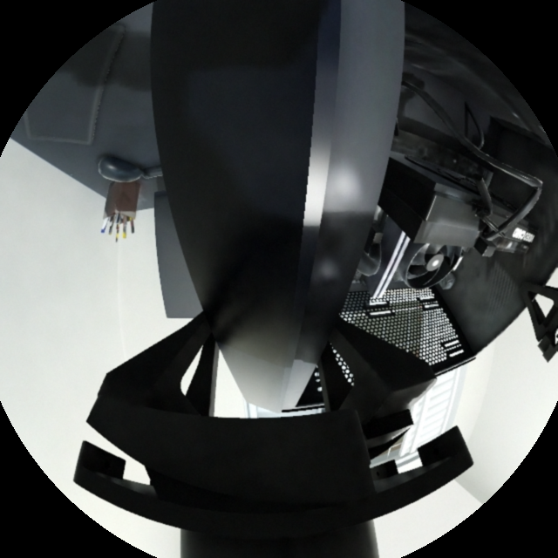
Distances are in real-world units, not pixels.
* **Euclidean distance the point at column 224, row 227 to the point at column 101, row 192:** 27.2 inches.
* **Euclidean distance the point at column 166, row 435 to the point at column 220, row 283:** 1.9 inches.
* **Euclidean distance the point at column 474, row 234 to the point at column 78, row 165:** 27.3 inches.
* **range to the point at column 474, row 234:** 4.5 inches.
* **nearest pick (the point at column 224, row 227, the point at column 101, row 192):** The point at column 224, row 227.
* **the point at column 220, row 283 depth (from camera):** 2.6 inches.
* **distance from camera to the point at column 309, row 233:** 1.8 inches.
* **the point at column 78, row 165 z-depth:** 11.0 inches.
